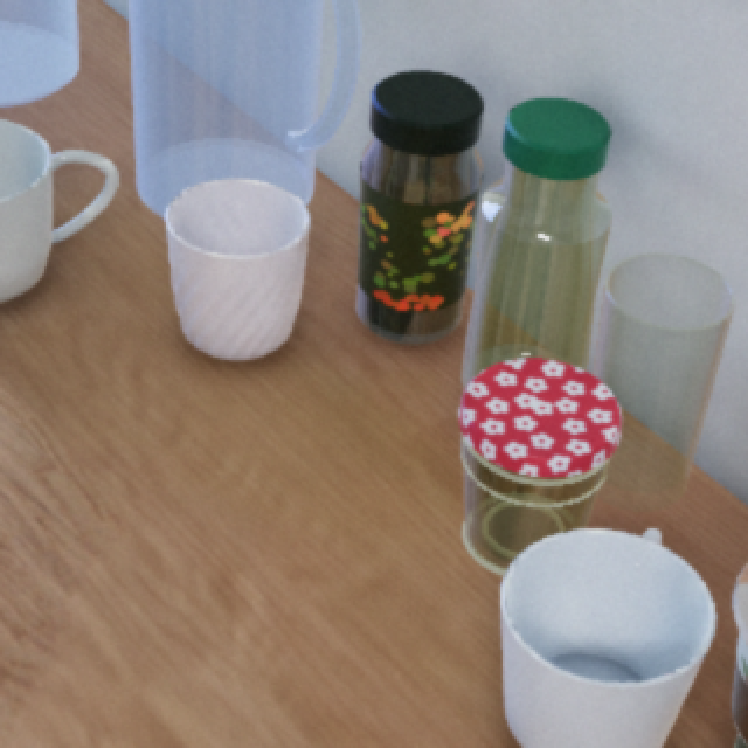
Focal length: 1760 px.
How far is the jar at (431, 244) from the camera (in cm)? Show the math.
Physical size: about 6.7 cm
Edges: (358, 237), (472, 248)
Apparent size = sqrt((472 - 358)^2 + (248 - 237)^2) = 115 px
Depth = focal length * physical size / apparent size = 1760 * 6.7 / 115 = 102.5 cm
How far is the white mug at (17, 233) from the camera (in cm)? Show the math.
Physical size: about 10.5 cm
Edges: (17, 124), (17, 296)
Apparent size = 296 - 124 = 172 px
Depth = focal length * physical size / apparent size = 1760 * 10.5 / 172 = 107.4 cm
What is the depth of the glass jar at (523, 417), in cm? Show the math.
Physical size: about 8.2 cm
Edges: (458, 417), (621, 417)
Apparent size = 621 - 458 = 163 px
Depth = focal length * physical size / apparent size = 1760 * 8.2 / 163 = 88.5 cm
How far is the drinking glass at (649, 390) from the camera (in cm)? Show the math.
Physical size: about 14.1 cm
Edges: (626, 509), (677, 255)
Apparent size = sqrt((677 - 626)^2 + (509 - 255)^2) = 259 px
Depth = focal length * physical size / apparent size = 1760 * 14.1 / 259 = 95.8 cm
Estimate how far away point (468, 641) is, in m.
0.88
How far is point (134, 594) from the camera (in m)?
0.88
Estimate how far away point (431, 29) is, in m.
1.05
